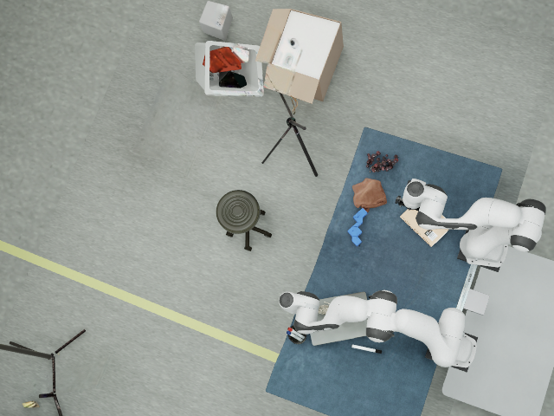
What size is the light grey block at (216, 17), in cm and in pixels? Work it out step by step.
Real size ≈ 20.8 cm
Edge pixels: (210, 35), (221, 4)
Size in pixels = √((221 - 210)² + (35 - 4)²) = 33 px
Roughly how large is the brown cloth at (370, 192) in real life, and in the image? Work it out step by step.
Real size ≈ 16.2 cm
Edge pixels: (353, 201), (382, 187)
Size in pixels = √((382 - 353)² + (201 - 187)²) = 32 px
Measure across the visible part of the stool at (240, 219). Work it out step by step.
Real size ≈ 21.6 cm
Edge pixels: (226, 230), (259, 207)
Size in pixels = √((259 - 226)² + (230 - 207)²) = 40 px
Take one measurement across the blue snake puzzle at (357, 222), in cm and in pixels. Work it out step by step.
Real size ≈ 17.1 cm
Edge pixels: (353, 243), (360, 209)
Size in pixels = √((360 - 353)² + (243 - 209)²) = 35 px
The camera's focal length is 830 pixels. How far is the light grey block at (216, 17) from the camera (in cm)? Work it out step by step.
Distance = focal length · real size / size in pixels = 830 · 20.8 / 33 = 523.2 cm
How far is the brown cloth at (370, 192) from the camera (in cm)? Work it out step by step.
Distance = focal length · real size / size in pixels = 830 · 16.2 / 32 = 420.2 cm
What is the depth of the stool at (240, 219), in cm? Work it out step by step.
Distance = focal length · real size / size in pixels = 830 · 21.6 / 40 = 448.2 cm
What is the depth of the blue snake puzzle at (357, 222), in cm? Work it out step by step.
Distance = focal length · real size / size in pixels = 830 · 17.1 / 35 = 405.5 cm
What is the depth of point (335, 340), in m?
3.963
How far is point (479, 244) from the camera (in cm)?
360.1
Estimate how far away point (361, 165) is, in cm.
418.1
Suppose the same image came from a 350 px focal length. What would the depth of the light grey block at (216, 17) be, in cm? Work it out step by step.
Distance = focal length · real size / size in pixels = 350 · 20.8 / 33 = 220.6 cm
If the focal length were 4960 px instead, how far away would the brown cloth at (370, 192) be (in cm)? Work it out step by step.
Distance = focal length · real size / size in pixels = 4960 · 16.2 / 32 = 2511.0 cm
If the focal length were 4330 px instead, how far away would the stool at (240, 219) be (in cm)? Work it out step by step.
Distance = focal length · real size / size in pixels = 4330 · 21.6 / 40 = 2338.2 cm
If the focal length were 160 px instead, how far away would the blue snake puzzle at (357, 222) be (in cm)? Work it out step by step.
Distance = focal length · real size / size in pixels = 160 · 17.1 / 35 = 78.2 cm
